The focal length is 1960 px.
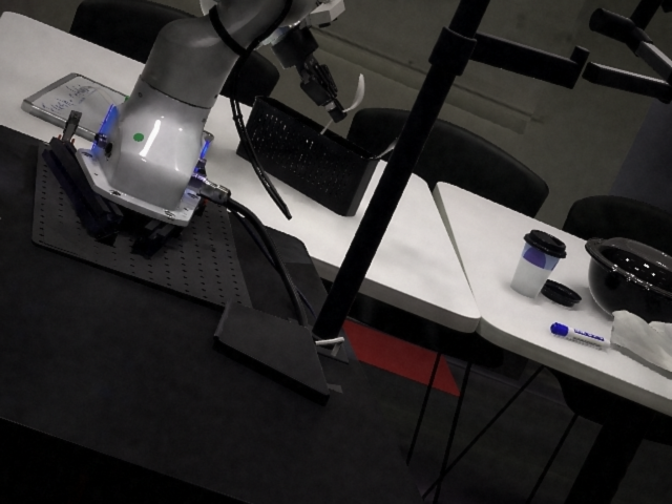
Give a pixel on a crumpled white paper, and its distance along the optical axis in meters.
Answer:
(649,347), 3.387 meters

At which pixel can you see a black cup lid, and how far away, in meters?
(562,298), 3.506 meters

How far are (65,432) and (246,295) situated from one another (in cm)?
67.4

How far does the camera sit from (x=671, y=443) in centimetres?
405.5

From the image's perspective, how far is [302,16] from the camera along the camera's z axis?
2708mm

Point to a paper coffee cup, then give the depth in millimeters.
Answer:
[540,267], 3444 millimeters

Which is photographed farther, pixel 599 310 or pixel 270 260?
pixel 599 310

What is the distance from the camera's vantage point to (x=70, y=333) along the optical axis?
2.256 meters

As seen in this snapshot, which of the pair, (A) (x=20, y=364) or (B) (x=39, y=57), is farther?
(B) (x=39, y=57)

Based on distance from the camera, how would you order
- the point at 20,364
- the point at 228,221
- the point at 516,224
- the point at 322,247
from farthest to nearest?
the point at 516,224 > the point at 322,247 > the point at 228,221 > the point at 20,364

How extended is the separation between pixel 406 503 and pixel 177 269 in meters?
0.562

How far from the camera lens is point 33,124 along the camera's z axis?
3164mm

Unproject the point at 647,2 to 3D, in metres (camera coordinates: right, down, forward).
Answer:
(0.483, -0.387, 3.043)

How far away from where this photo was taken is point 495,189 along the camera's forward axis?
4.294 metres

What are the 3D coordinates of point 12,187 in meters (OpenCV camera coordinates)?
(-0.441, -0.088, 2.672)

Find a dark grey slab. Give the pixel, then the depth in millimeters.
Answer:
[273, 358], 2421 millimeters

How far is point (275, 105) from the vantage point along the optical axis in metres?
3.566

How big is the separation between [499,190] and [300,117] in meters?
0.867

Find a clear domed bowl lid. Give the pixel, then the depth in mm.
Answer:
[630, 263], 3547 mm

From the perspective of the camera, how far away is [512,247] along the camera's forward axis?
377.9 centimetres

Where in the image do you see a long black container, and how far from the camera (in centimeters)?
(345,193), 343.5 centimeters

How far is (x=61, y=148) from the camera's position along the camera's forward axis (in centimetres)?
279.4

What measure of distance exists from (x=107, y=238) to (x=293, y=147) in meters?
0.985
